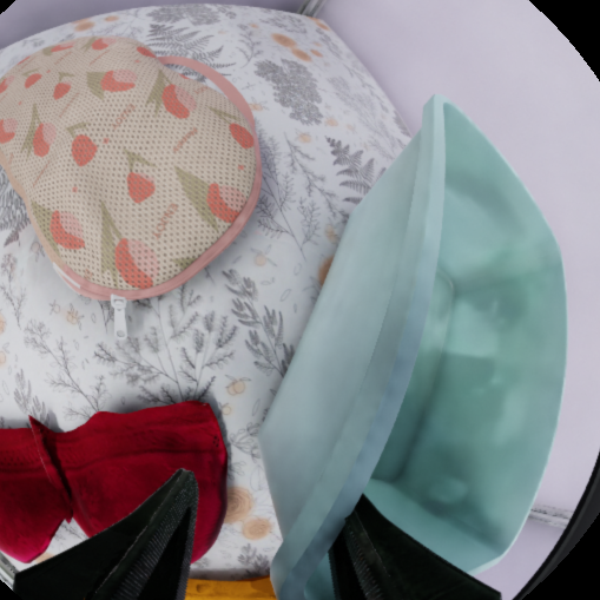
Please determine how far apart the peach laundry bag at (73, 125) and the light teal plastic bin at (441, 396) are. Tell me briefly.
Just about 38.5 cm.
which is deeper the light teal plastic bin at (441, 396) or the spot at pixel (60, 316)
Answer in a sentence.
The light teal plastic bin at (441, 396), it's more distant.
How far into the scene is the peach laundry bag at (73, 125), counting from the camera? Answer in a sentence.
It's about 10.0 cm away.
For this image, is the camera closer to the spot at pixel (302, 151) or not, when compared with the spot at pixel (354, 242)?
nope
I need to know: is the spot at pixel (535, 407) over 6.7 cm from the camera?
yep
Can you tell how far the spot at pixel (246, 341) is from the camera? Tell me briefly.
Roughly 19.7 cm.
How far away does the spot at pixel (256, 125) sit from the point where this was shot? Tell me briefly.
Depth: 22.3 cm.
